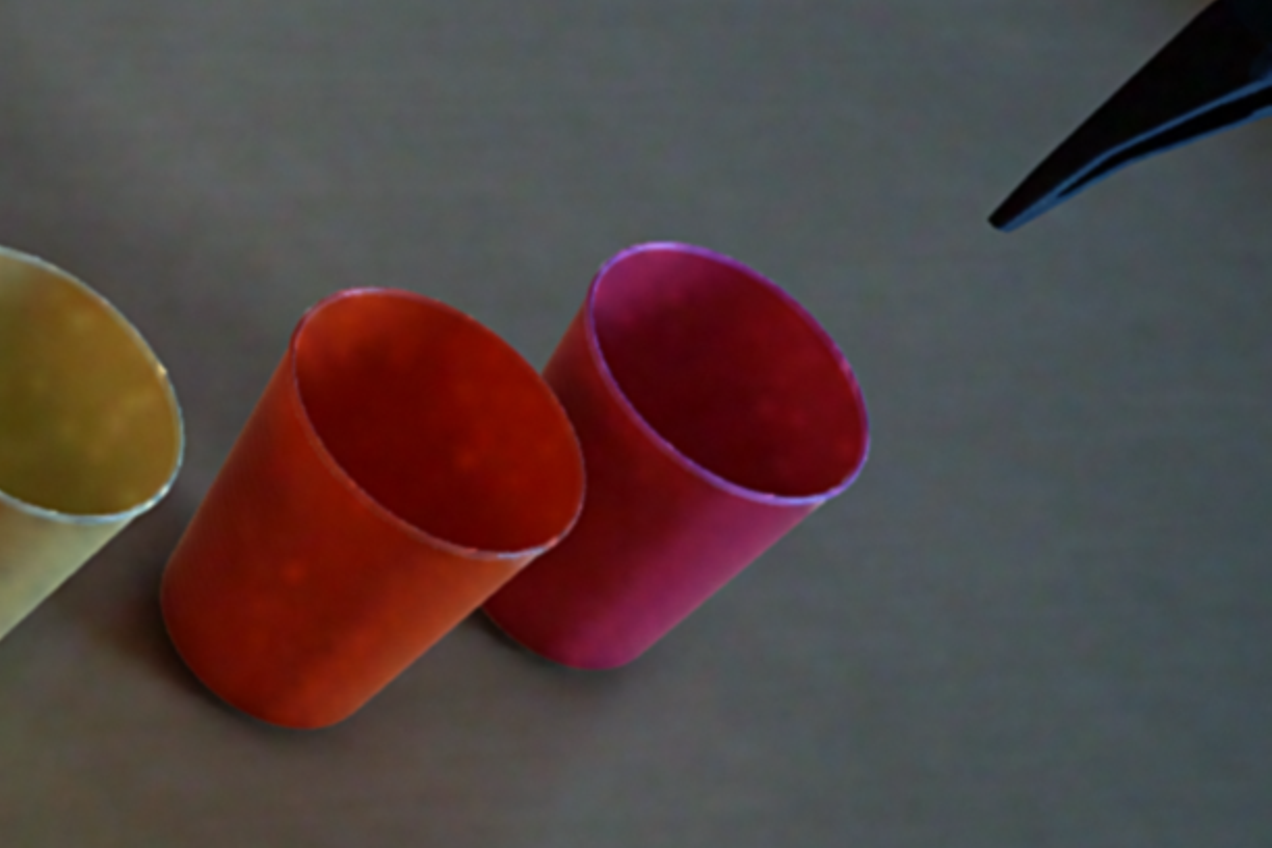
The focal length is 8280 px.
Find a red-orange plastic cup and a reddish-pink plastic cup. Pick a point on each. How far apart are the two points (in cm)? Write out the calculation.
Red-orange plastic cup: at (458, 443), depth ≈ 187.6 cm
Reddish-pink plastic cup: at (676, 346), depth ≈ 193.9 cm
Gap in the image plane ≈ 5.8 cm
Depth gap = 193.9 − 187.6 = 6.3 cm
Total distance = √(gap in the image plane² + depth gap²) = √(5.8² + 6.3²) = 8.6 cm
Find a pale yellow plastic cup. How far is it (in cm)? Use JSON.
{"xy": [3, 495], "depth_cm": 174.5}
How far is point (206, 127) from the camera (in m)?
1.99
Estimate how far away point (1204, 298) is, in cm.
215.4
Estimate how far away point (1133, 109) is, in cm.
184.9
